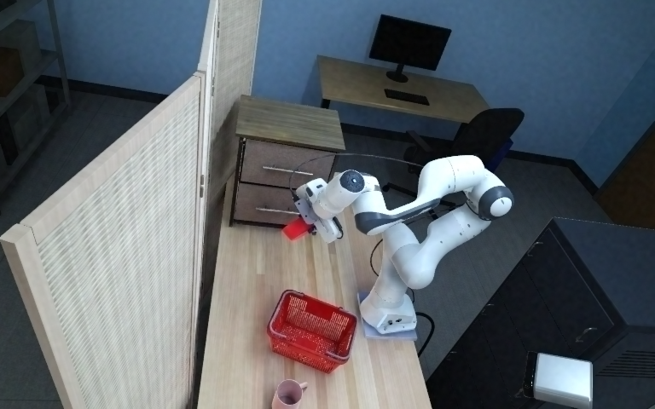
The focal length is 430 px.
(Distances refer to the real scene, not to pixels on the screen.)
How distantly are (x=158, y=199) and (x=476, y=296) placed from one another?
272.7 cm

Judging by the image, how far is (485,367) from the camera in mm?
1544

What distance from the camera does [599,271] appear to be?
1159mm

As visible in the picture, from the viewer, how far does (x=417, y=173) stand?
3.155 m

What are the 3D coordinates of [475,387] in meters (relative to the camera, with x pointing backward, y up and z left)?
(-1.591, -0.682, -0.552)

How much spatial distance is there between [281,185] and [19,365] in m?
1.508

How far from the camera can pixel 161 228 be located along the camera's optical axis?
0.695 meters

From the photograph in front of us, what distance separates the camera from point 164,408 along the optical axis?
3.535ft

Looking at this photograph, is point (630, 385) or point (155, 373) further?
point (630, 385)

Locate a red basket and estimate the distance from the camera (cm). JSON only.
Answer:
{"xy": [315, 304], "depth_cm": 149.0}

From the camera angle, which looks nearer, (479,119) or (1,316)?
(1,316)

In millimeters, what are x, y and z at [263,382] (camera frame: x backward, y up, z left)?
(-1372, -572, 204)

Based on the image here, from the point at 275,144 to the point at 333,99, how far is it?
5.471 ft

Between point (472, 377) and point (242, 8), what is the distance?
1.612 meters

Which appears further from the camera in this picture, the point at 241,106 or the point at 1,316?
the point at 1,316

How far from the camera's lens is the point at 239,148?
1.591 meters

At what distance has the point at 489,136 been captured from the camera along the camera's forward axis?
2.841 metres

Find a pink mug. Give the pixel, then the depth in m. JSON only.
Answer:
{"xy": [284, 399], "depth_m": 1.342}

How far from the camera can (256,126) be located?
1613 mm
